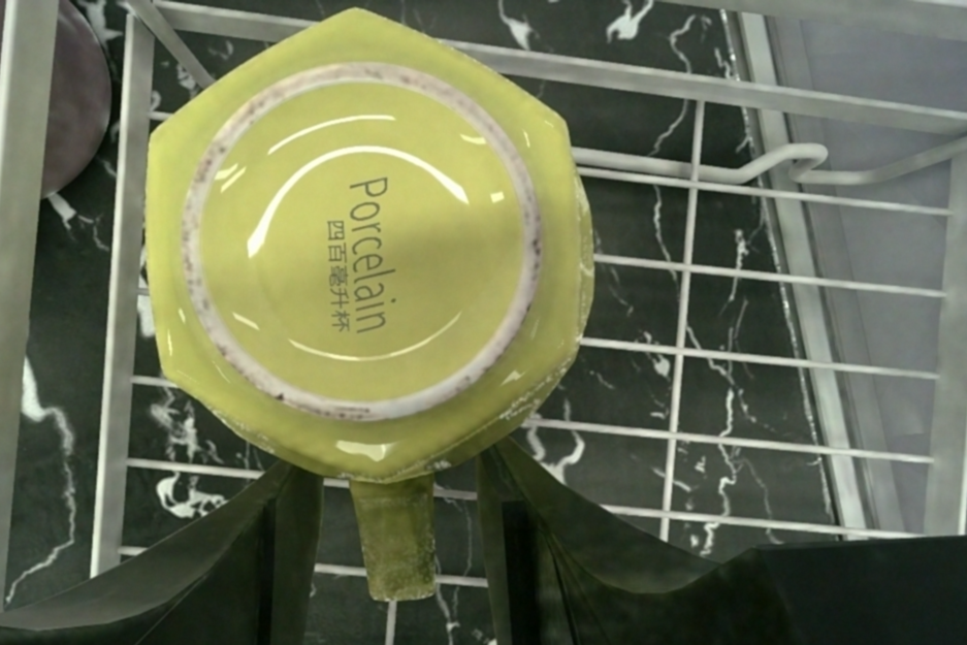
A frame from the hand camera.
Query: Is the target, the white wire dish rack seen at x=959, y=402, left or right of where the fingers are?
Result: right
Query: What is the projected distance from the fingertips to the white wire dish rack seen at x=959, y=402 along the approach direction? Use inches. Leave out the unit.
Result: 1.1
